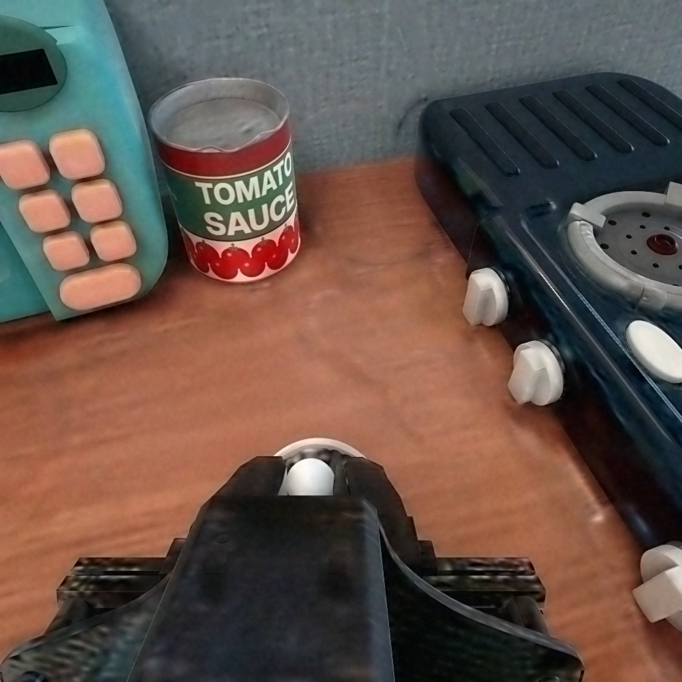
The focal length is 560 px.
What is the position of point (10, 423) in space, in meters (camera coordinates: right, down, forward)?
(-0.150, 0.037, 0.252)

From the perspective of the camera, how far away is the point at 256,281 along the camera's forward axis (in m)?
0.31

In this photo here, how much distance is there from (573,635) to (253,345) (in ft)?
0.59

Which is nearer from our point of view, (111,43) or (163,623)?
(163,623)

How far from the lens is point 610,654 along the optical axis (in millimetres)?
191

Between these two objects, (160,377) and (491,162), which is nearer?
(160,377)

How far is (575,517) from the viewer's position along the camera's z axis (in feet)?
0.73

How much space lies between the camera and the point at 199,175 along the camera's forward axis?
25.3 cm

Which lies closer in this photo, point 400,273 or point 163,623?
point 163,623

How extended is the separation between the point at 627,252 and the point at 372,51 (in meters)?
0.19

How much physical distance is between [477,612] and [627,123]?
322mm

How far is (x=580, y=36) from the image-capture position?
0.37 meters

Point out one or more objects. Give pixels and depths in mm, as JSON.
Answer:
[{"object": "can", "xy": [228, 168], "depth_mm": 250}]

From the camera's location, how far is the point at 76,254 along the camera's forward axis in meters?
0.25

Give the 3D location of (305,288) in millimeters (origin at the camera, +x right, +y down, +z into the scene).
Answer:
(-19, -29, 304)

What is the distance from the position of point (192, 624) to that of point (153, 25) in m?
0.32

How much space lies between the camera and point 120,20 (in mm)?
290

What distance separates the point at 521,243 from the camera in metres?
0.26
